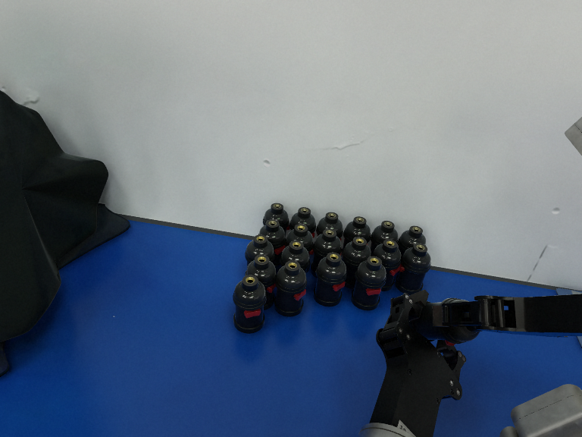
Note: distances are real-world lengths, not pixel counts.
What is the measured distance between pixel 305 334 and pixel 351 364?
0.225 feet

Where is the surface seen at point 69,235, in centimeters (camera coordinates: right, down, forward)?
(-31.8, 2.4, 60.3)

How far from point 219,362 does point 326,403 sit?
0.431ft

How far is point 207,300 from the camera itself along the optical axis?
56.9 centimetres

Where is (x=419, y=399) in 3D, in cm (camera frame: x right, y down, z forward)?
(10.4, 14.7, 34.2)

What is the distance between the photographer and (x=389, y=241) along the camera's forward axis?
586 mm

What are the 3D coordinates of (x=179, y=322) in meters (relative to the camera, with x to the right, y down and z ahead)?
(-0.141, 0.131, 0.535)

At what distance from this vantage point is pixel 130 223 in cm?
69.5

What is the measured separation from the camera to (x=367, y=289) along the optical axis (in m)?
0.554

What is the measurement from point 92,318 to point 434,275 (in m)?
0.487

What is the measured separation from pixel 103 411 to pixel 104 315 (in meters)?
0.134

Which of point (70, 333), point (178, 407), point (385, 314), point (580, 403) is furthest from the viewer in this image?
point (385, 314)

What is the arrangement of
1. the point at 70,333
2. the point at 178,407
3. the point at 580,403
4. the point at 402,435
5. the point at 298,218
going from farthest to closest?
the point at 298,218
the point at 70,333
the point at 178,407
the point at 402,435
the point at 580,403

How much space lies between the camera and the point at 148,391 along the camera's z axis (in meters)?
0.454

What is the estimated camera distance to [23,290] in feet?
1.507

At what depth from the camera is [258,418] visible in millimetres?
439

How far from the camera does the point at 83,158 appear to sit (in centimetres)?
63.9

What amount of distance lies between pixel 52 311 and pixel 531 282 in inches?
26.96

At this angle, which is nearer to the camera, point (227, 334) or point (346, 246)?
point (227, 334)

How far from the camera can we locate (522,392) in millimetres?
489

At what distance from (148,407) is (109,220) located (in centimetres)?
34.8

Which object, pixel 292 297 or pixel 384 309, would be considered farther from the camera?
pixel 384 309

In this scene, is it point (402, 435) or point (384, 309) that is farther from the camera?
point (384, 309)
